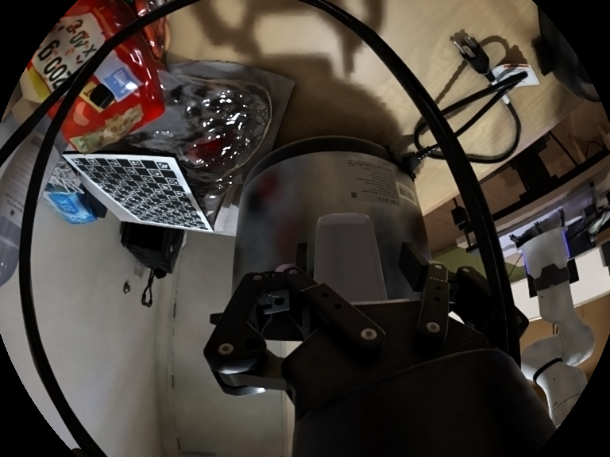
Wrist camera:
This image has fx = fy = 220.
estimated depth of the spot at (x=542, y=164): 33.1 cm
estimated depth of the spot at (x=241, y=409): 134.9 cm
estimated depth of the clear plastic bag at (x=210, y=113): 18.4 cm
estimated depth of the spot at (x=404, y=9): 11.0 cm
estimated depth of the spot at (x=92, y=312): 49.7 cm
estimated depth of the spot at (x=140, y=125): 16.5 cm
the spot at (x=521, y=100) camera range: 15.8 cm
